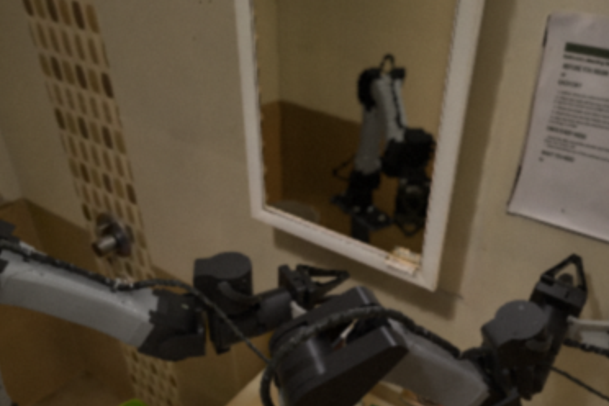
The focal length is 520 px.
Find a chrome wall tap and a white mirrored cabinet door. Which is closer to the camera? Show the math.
Chrome wall tap: at (121, 248), depth ≈ 155.5 cm
White mirrored cabinet door: at (364, 126), depth ≈ 77.0 cm
Comparison: 77.0 < 155.5
Closer: white mirrored cabinet door
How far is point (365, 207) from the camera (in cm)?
83.9
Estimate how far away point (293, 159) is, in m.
0.876
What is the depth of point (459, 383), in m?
0.587
